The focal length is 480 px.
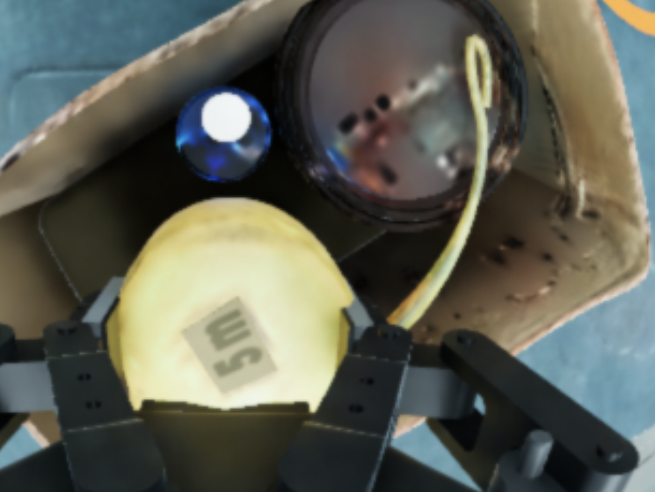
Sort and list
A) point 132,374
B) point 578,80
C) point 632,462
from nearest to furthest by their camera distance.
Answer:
point 632,462, point 132,374, point 578,80

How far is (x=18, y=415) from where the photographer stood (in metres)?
0.093

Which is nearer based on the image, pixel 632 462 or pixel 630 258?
pixel 632 462

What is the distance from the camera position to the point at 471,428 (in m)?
0.108

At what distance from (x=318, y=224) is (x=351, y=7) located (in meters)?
0.086

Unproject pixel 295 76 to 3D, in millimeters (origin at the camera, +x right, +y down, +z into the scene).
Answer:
(-9, -53, 143)

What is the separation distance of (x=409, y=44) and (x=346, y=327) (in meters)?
0.095

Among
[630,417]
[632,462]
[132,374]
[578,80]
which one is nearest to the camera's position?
[632,462]

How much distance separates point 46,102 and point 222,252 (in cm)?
20.5

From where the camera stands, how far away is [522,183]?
0.219 meters

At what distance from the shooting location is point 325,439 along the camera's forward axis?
0.064 meters

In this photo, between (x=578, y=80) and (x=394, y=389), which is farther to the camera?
(x=578, y=80)

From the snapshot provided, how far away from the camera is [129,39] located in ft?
0.788

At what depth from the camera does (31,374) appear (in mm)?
92

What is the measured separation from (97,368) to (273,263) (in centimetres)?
5.4

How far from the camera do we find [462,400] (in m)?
0.109

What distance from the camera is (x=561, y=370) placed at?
37.1 cm

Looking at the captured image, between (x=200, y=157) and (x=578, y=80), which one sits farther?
(x=578, y=80)

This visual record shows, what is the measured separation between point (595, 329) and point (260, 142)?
0.360 m

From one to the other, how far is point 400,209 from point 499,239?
0.063 m

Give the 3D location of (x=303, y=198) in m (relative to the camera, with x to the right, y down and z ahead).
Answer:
(-0.009, -0.019, 0.189)

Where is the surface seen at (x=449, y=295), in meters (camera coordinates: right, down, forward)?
(0.049, 0.021, 0.188)

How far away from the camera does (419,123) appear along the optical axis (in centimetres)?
15.9
